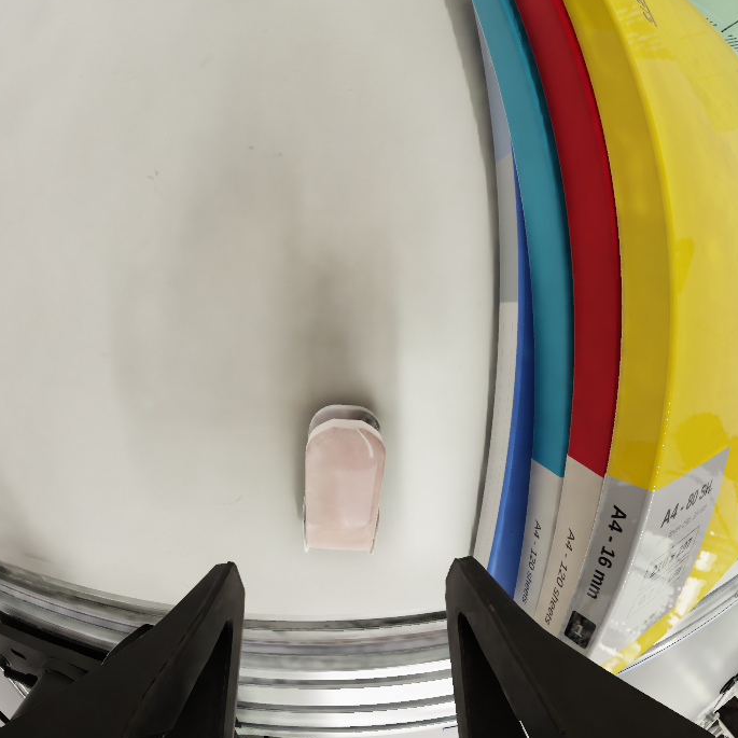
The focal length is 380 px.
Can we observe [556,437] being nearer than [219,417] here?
Yes

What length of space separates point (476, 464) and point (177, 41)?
0.779 feet

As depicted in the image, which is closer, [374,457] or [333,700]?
[374,457]

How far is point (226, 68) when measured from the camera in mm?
117

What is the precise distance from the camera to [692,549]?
0.091 meters

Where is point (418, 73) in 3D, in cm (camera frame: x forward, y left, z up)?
(12.3, -2.2, 12.4)

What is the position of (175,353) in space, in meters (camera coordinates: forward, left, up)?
(0.134, 0.076, 0.006)

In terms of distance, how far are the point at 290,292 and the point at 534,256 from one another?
0.088 metres

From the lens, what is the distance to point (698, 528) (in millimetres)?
90

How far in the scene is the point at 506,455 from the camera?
0.131 meters

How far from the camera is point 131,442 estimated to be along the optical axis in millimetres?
137

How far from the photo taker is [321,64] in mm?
120

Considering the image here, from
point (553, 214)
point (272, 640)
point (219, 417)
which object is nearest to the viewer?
point (553, 214)

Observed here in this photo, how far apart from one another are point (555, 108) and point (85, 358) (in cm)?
20.3

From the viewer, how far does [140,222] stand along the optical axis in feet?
0.409

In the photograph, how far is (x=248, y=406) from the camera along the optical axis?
0.139 meters

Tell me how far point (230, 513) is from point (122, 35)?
24.5 cm

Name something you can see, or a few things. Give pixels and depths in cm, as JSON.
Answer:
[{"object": "teal blue folder", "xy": [553, 295], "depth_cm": 10.9}, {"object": "pink stapler", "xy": [340, 506], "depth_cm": 11.5}, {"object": "red folder", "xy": [606, 346], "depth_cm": 8.8}]
